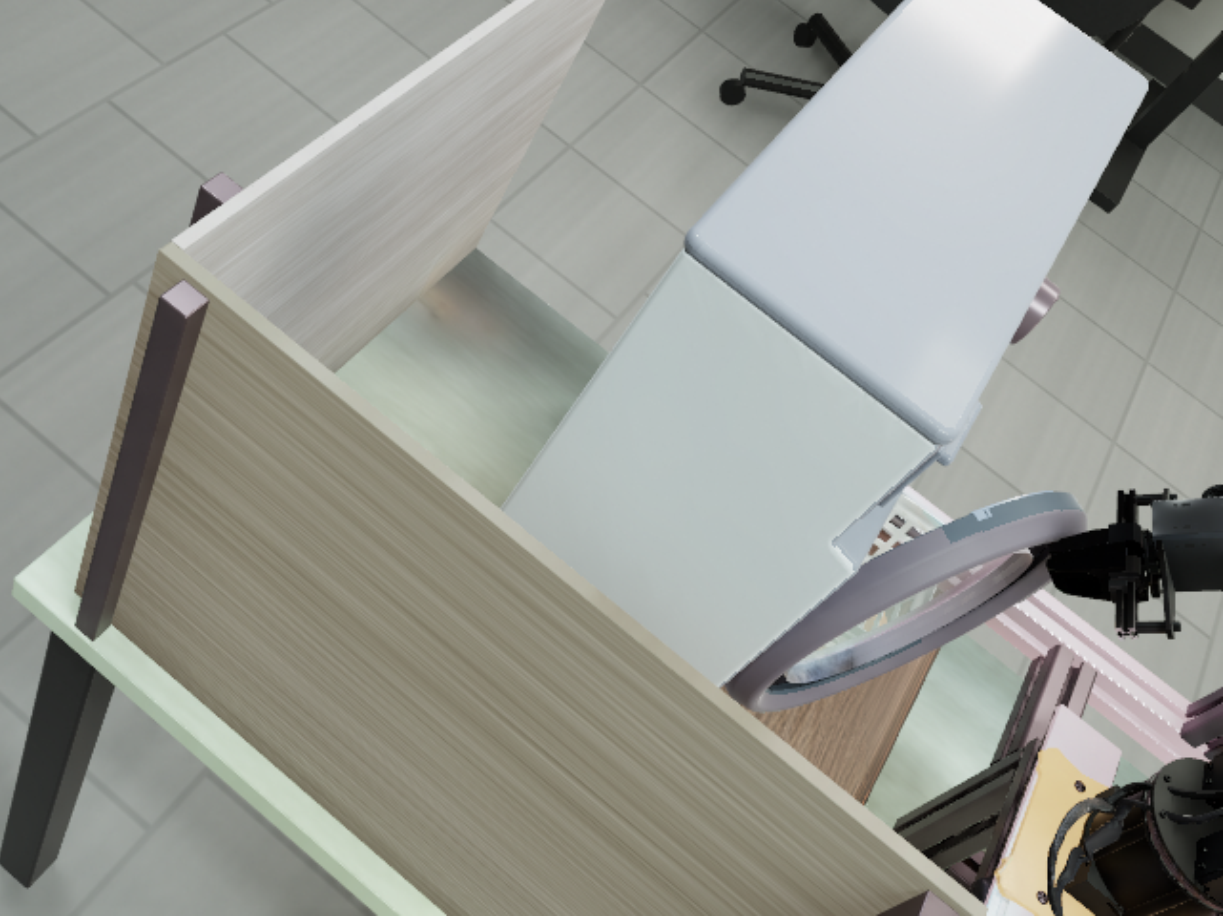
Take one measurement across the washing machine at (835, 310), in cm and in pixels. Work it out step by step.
Actual span: about 14.2 cm
Endpoints: (704, 212), (970, 411)
Span in the image = sqrt((970 - 704)^2 + (411 - 212)^2) = 332 px
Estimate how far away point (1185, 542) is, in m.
0.708
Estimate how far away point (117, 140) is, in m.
2.305
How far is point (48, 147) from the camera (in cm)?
224.4
